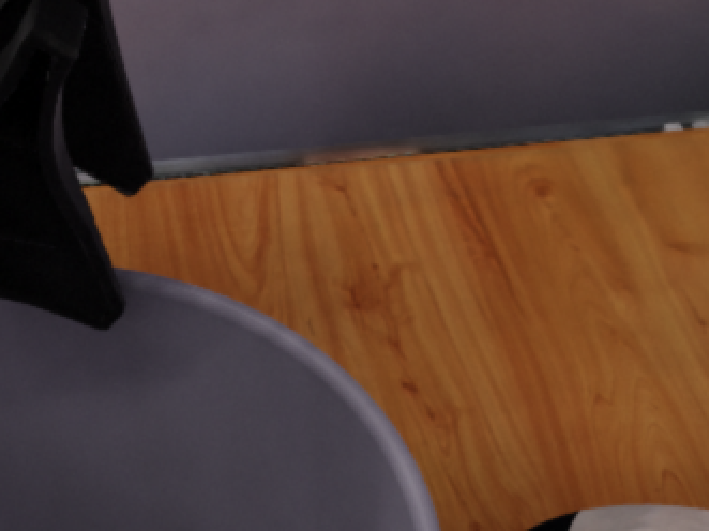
1. whats closer to the camera the point at <440, 474> or the point at <504, 90>
The point at <440, 474>
2. What's farther from the viewpoint: the point at <253, 247> or the point at <701, 65>?
The point at <701, 65>
3. What distance separates the point at <110, 352> from the camera? Round it. Spell it out.
Fifty-five centimetres
